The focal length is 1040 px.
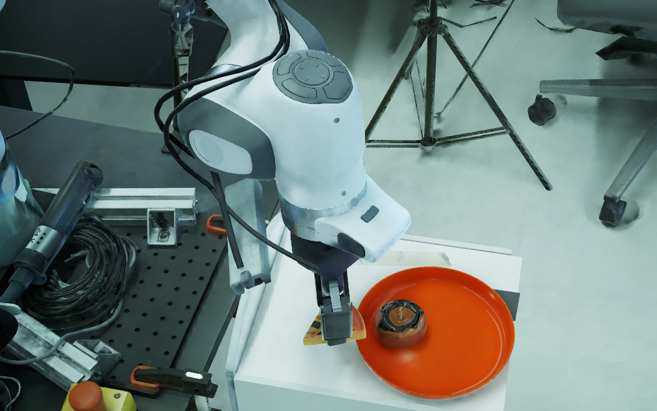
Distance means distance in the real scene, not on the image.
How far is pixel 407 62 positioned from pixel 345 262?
135.5cm

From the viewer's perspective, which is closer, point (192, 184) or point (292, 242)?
point (292, 242)

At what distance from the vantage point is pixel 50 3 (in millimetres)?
1883

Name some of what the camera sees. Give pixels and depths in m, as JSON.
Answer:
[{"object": "dark grey cylinder", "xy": [73, 187], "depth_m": 1.416}, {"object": "grey cable", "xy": [106, 323], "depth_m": 1.334}, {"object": "brown donut toy", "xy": [408, 323], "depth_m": 1.176}, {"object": "black orange clamp", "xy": [190, 380], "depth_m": 1.242}]

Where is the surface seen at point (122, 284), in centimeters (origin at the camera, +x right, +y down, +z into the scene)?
(-27.2, 10.4, 137.0)

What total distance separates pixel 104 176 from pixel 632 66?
5.752 ft

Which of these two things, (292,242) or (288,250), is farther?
(288,250)

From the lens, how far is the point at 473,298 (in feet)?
4.046

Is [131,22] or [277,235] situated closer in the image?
[277,235]

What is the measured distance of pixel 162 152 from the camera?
1.586 metres

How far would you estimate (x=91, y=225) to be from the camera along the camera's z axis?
1431 millimetres

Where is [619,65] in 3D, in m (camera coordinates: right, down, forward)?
(0.792, -0.382, 2.829)

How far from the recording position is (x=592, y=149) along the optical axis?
102.33 inches

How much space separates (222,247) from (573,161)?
4.514 feet

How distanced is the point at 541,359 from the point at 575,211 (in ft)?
1.461

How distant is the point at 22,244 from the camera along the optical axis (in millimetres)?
1359

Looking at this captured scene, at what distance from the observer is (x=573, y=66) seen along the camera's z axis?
283.0 cm

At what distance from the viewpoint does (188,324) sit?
134.2cm
